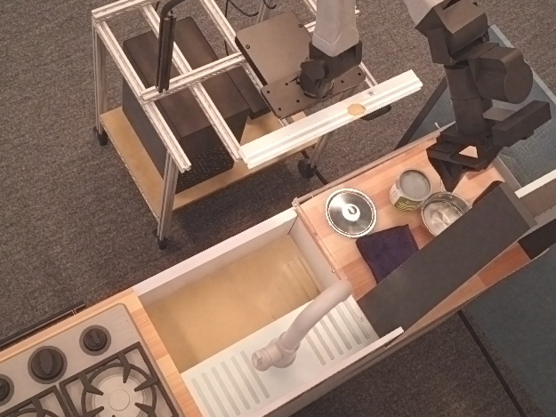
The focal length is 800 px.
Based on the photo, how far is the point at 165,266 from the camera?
1.863 metres

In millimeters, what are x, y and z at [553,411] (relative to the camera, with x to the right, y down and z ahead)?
(632, 465, 1846)

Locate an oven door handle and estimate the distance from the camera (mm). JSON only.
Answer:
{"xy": [80, 305], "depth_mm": 1315}

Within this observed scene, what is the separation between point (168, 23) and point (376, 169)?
1.528 feet

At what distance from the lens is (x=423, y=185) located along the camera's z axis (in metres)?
1.412

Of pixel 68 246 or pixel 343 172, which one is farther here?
pixel 343 172

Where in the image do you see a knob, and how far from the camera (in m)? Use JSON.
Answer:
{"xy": [44, 363], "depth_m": 1.181}

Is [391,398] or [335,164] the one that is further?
[335,164]

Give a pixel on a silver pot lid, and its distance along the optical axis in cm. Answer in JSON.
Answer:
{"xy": [347, 205], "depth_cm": 141.4}

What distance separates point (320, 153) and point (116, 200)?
1.649 feet

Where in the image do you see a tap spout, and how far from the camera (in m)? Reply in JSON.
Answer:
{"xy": [328, 303], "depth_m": 1.101}

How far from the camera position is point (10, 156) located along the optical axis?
1.903 m

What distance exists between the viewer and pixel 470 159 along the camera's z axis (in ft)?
3.729

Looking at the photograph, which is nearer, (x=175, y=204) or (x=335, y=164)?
(x=175, y=204)

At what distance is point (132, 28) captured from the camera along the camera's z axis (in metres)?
2.116

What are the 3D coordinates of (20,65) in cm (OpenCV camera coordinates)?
(-65.7, -36.5, 200.9)

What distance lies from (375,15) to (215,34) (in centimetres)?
47.6

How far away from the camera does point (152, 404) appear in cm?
119.3

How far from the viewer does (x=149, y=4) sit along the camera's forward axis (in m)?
1.539

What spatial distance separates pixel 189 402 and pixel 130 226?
0.738m

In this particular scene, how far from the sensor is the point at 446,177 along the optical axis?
3.986 feet
